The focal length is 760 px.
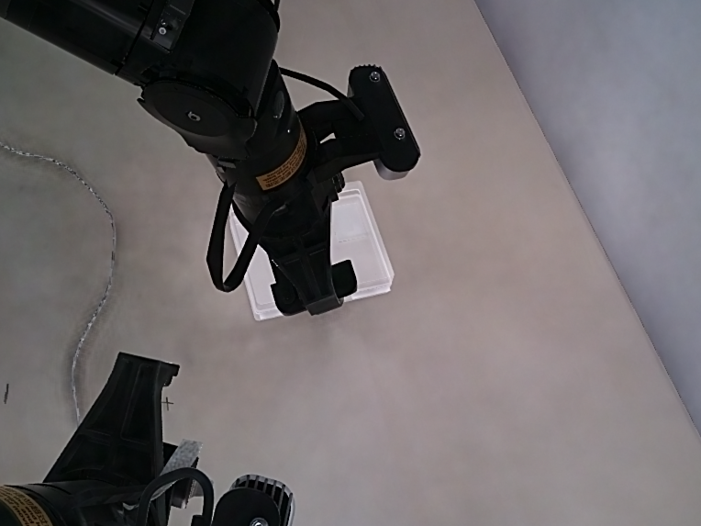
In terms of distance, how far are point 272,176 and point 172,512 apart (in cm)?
23.5

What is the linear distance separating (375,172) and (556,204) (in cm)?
16.1

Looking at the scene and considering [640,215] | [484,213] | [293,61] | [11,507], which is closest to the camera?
[11,507]

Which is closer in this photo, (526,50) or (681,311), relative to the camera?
(681,311)

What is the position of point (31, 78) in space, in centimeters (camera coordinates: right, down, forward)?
(-26.5, -15.3, 64.8)

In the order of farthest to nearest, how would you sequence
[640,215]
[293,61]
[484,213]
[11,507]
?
[293,61] → [484,213] → [640,215] → [11,507]

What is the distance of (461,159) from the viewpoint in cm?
66.8

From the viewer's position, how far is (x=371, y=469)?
0.527 m

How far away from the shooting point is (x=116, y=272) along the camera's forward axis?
57.4cm

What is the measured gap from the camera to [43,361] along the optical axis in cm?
53.5

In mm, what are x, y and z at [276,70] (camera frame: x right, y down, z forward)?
(-38, -99, 394)

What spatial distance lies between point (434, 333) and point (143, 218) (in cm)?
24.4

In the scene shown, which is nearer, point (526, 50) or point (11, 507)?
point (11, 507)

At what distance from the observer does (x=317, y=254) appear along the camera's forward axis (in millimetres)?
489

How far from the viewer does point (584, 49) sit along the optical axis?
61.2 centimetres

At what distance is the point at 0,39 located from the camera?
663 millimetres

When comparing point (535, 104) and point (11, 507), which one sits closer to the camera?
point (11, 507)

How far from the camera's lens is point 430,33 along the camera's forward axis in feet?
2.414

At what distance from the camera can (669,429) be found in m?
0.571

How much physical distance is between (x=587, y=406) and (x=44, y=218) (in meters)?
0.440

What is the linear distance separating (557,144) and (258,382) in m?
0.345

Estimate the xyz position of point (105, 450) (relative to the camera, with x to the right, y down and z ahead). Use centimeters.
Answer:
(-10.4, 8.0, 32.3)

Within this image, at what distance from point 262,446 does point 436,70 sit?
1.275 feet
